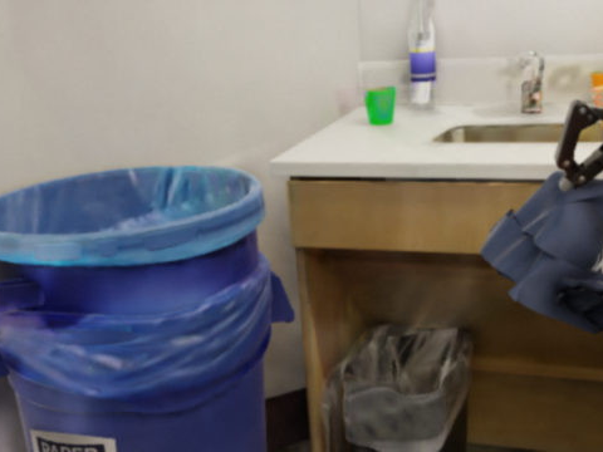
<question>What's the range from the camera to the blue hooded sweatshirt seen at <587, 229>? Answer in meters. Just the number.</question>
<answer>0.77</answer>
<question>What's the range from the camera to the blue trash bin seen at <118, 314>? Answer in meters. Just the number.</question>
<answer>1.57</answer>
<question>What's the range from the camera to the green cup seen at <377, 102>? Answer in meters. Just the number.</question>
<answer>2.06</answer>
